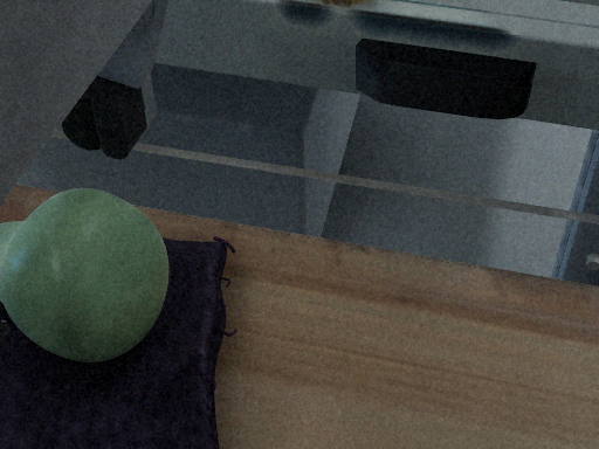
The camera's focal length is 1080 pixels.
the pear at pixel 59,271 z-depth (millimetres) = 234
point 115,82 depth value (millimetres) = 250
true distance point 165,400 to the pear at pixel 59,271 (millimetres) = 42
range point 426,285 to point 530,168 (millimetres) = 468
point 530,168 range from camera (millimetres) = 740
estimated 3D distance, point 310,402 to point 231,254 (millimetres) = 51
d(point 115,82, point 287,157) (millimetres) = 337
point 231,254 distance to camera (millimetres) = 299
